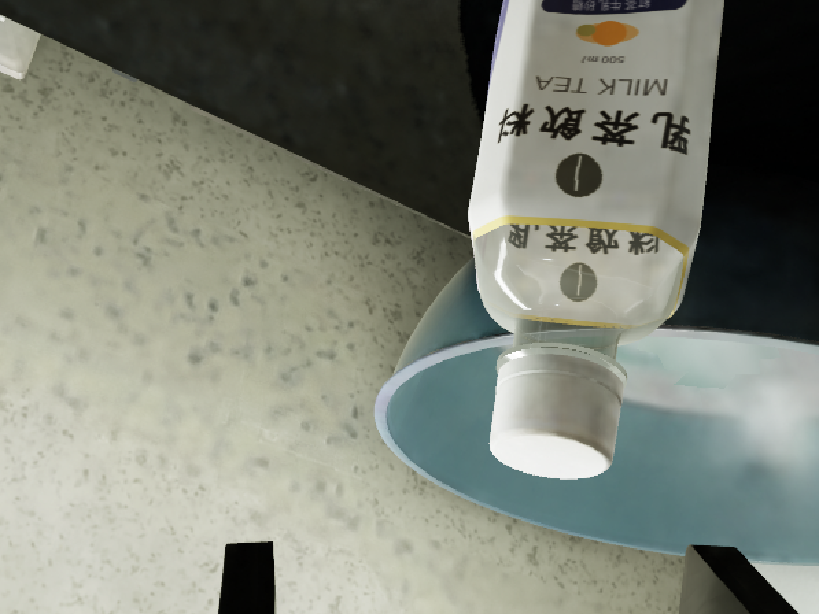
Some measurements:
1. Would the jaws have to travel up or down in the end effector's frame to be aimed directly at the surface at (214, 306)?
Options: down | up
down
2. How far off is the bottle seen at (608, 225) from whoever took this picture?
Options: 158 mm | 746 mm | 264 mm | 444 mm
264 mm
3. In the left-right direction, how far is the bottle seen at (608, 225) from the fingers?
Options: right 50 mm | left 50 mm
right 50 mm
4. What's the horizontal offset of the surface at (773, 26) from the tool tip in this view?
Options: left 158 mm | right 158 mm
right 158 mm
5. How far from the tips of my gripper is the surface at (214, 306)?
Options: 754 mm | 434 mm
434 mm
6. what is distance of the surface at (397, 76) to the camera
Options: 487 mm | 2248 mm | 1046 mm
487 mm
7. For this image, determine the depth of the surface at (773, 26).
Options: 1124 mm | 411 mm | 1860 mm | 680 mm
411 mm
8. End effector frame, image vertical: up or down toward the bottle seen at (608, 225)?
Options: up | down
up
